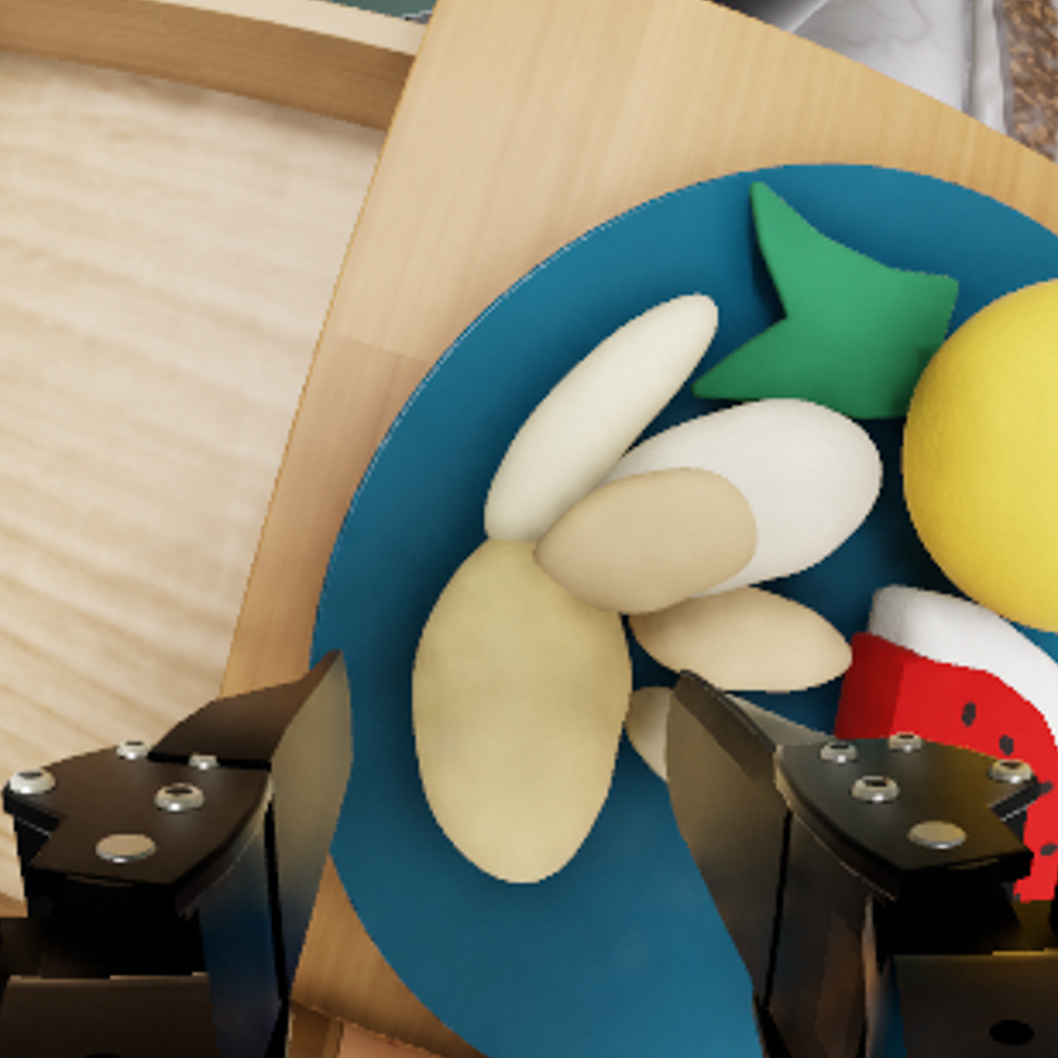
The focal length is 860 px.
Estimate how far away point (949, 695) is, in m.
0.163
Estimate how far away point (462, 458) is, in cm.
18.0
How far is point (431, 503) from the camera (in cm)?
18.1
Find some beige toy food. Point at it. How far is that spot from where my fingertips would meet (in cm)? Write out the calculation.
Where the fingertips would meet: at (508, 720), depth ~ 15.1 cm
Beige toy food: at (551, 565), depth ~ 15.9 cm
Ahead = object depth - fingertip depth = 15.9 - 15.1 = 0.8 cm
Right of the fingertips ~ 0.8 cm
Down from the fingertips ~ -2.8 cm
Straight-line distance = sqrt(ahead**2 + right**2 + down**2) = sqrt(0.8**2 + 0.8**2 + (-2.8)**2) = 3.0 cm
